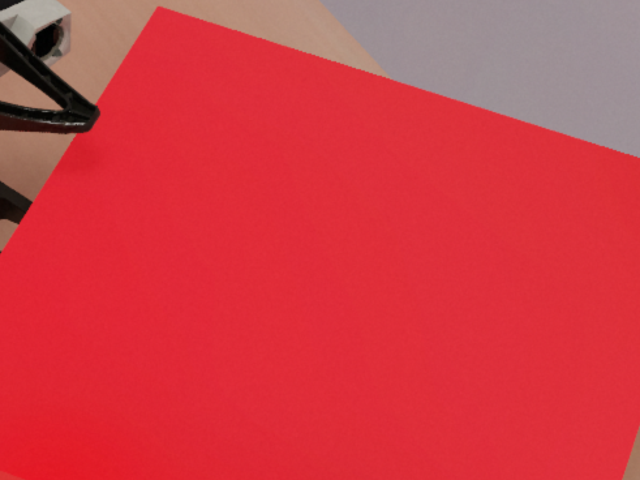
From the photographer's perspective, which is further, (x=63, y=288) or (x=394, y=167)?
(x=394, y=167)

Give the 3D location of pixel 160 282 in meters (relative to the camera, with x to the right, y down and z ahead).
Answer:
(-0.071, 0.019, 0.973)

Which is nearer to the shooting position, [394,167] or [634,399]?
[634,399]

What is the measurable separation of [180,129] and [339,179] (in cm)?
8.0

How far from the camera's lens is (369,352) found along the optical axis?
3.142ft

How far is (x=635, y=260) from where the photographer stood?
101.0 cm

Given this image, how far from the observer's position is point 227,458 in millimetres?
912

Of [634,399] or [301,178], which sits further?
[301,178]

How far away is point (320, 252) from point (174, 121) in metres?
0.104

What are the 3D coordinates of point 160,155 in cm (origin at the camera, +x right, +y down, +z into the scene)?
(-7.5, -4.0, 102.4)

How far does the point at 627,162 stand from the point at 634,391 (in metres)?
0.141

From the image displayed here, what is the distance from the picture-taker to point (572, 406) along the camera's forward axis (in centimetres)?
94.9

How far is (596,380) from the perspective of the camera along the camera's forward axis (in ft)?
3.149

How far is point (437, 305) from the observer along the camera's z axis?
0.979 metres

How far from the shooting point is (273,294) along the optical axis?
0.975 meters

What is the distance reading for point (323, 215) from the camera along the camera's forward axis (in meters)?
1.009

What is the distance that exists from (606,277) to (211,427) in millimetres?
204

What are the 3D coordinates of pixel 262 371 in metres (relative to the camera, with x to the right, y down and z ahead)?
(-0.025, 0.057, 0.945)

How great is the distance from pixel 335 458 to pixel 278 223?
0.133 m

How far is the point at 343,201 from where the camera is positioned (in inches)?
40.01

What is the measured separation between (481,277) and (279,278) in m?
0.093
